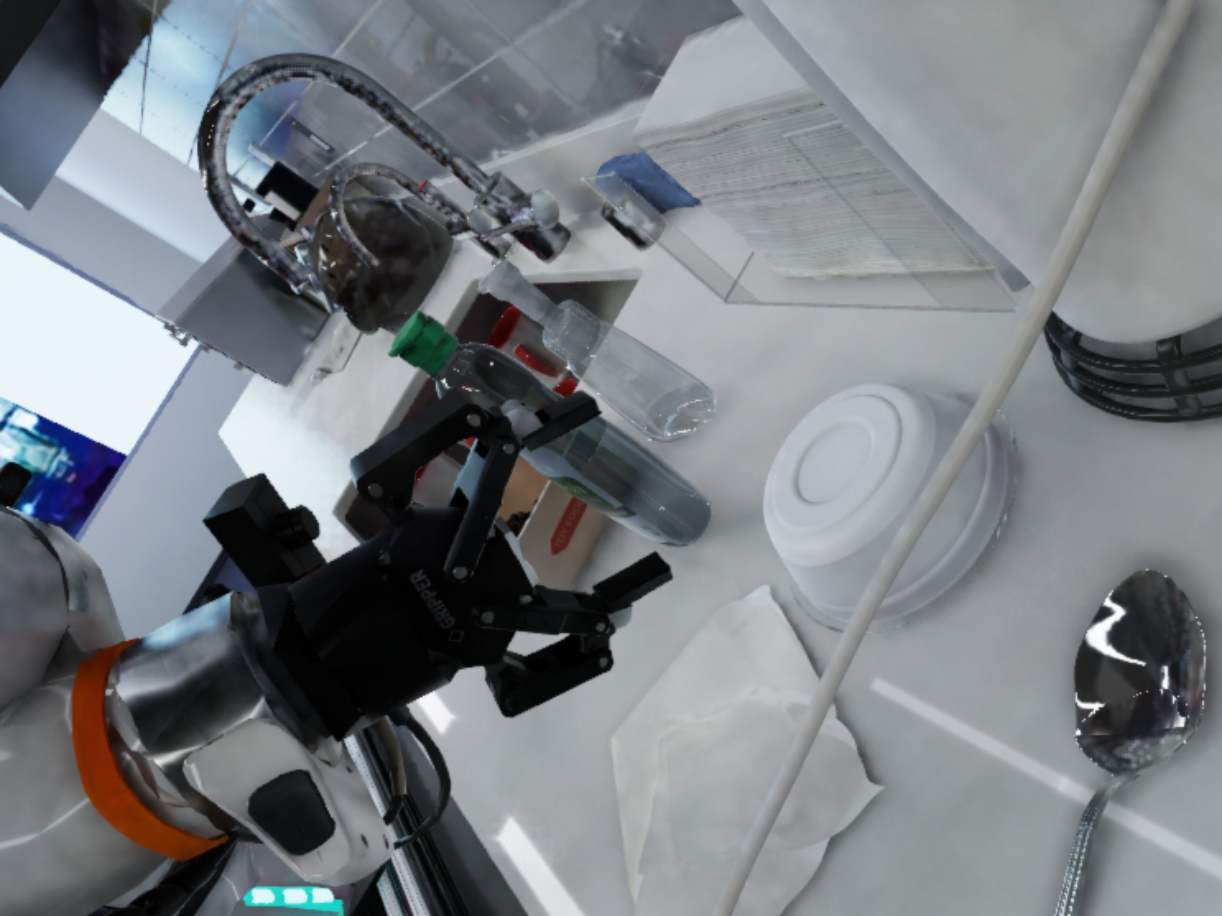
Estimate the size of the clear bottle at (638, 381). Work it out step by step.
Actual size ~ 10.2 cm
Edges: (593, 347), (700, 429)
Apparent size = sqrt((700 - 593)**2 + (429 - 347)**2) = 135 px
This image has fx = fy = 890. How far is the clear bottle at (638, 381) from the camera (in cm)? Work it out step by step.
Distance from the camera = focal length * actual size / apparent size = 890 * 10.2 / 135 = 67.2 cm
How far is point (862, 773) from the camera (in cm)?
42.1
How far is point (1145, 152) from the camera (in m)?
0.299
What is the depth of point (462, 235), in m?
1.259
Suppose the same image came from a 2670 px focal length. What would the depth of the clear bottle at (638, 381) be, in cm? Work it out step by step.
Distance from the camera = focal length * actual size / apparent size = 2670 * 10.2 / 135 = 201.7 cm
